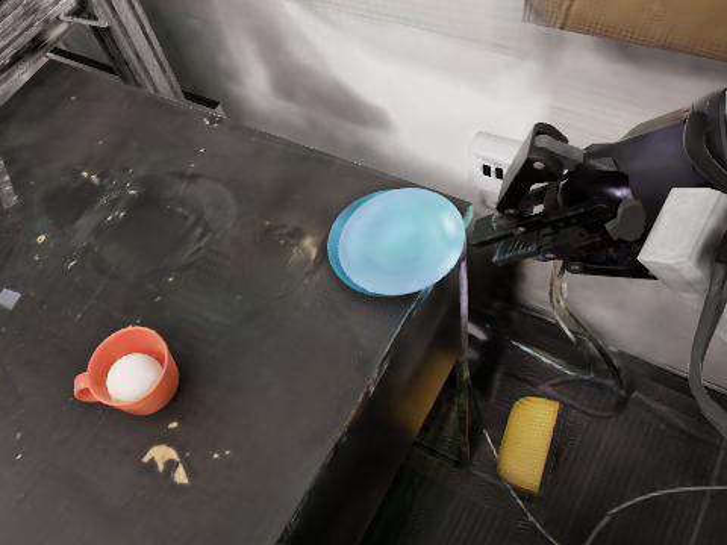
<question>What's the distance between the blue plate located at column 376, row 259 and the orange-red cup located at column 115, row 348? [centimetres] Format: JSON</question>
<answer>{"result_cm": 20.3}</answer>
<question>I want to know how far pixel column 527, row 535 is from the yellow block located at column 526, row 459. [centimetres] Format: JSON</question>
<answer>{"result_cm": 12.6}</answer>
<question>Give an estimate of the distance between pixel column 361, row 285 and pixel column 506, row 215. [centimetres] Format: JSON</question>
<answer>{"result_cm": 13.0}</answer>
